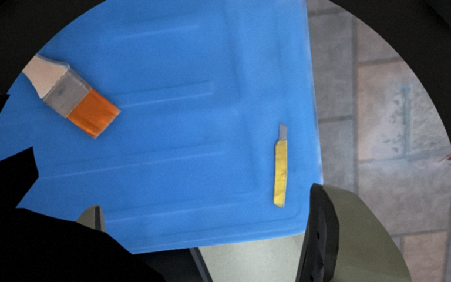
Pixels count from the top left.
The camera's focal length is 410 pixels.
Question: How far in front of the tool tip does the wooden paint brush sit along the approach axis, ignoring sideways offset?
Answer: It's 0.156 m.

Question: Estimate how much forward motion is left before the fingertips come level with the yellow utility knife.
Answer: I'd say 0.153 m.

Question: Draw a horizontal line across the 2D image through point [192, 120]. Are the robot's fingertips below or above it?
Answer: The robot's fingertips appear below point [192, 120] in the 2D image.

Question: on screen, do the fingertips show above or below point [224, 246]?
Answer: In the photo, the fingertips are above point [224, 246].

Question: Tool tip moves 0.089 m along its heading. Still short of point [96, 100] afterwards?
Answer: Yes

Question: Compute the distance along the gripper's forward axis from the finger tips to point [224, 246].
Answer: Looks like 0.278 m.

